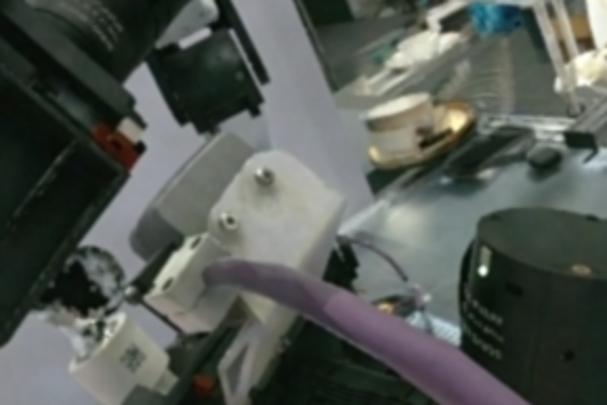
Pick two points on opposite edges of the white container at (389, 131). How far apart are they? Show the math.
Real size ≈ 12.2 cm
Edge pixels: (367, 138), (434, 115)
Size in the image = sqrt((434 - 367)^2 + (138 - 115)^2) = 71 px
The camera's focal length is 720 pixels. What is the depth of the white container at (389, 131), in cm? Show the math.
Distance = focal length * real size / size in the image = 720 * 12.2 / 71 = 123.7 cm
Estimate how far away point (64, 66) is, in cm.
25.4
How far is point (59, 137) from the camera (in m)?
0.255
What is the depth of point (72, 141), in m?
0.253
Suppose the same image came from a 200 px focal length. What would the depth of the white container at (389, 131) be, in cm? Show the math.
Distance = focal length * real size / size in the image = 200 * 12.2 / 71 = 34.4 cm
